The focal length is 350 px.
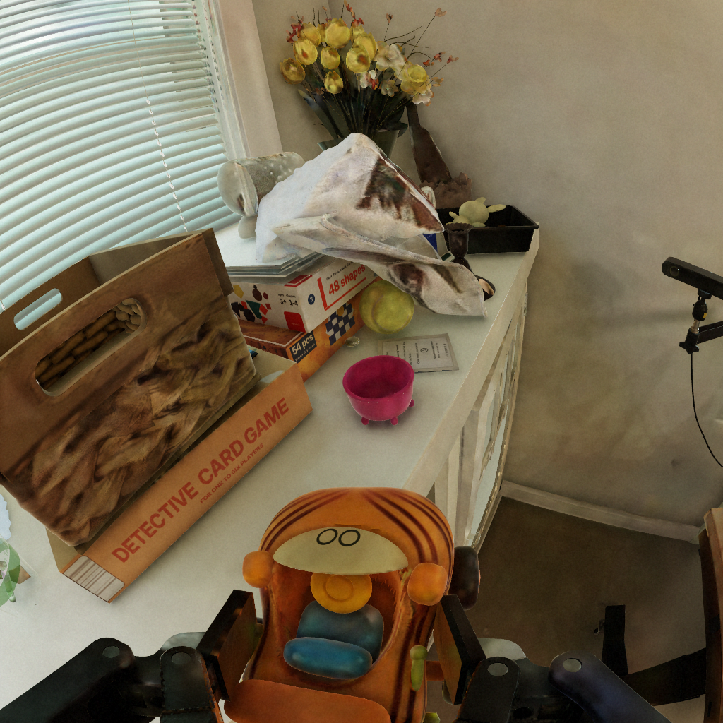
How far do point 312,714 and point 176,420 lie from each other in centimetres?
18.1

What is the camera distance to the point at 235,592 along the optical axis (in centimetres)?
9.9

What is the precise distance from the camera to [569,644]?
0.755 metres

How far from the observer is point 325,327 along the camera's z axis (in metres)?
0.365

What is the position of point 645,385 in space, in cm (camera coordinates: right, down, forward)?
(77.0, 6.4, 74.2)

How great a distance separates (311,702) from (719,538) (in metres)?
0.748

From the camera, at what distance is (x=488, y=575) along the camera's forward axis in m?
1.053

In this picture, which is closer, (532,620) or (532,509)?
(532,620)

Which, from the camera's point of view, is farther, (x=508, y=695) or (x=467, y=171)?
(x=467, y=171)

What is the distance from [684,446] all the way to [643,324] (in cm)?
46.5

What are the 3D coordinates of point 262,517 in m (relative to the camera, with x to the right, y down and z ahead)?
(-0.072, 0.112, 0.232)

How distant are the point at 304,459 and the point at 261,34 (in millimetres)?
780

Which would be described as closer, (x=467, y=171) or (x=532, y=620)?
(x=467, y=171)

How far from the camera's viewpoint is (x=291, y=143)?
0.639 m

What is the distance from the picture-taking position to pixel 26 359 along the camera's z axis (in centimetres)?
11.4

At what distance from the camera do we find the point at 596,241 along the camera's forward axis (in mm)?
643

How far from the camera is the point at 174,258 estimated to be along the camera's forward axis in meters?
0.178

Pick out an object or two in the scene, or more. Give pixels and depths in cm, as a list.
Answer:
- flower vase (380, 119): 64.3 cm
- wicker basket (102, 427): 15.5 cm
- pink cup (376, 380): 31.9 cm
- crumpled cloth bag (352, 220): 28.6 cm
- yellow-green ball (383, 310): 36.2 cm
